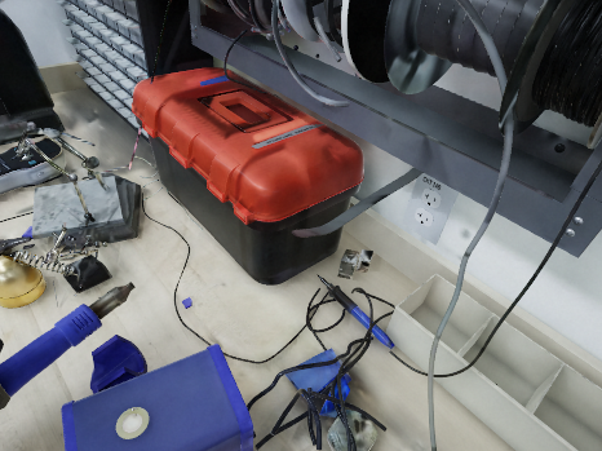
est. distance the blue handled soldering iron at column 336, row 291 to the gold dome at column 17, row 301: 19.0 in
the blue soldering station at column 208, row 432 → the spot at column 592, row 363 length: 19.6 in
the gold dome at column 17, row 301 vs the blue soldering station at column 208, row 432 farther: the gold dome
spatial distance the spot at column 44, row 123 to the soldering iron spring stand at column 80, row 282: 21.8 in
range to the red-lidded toolbox at column 225, row 178: 21.1 in
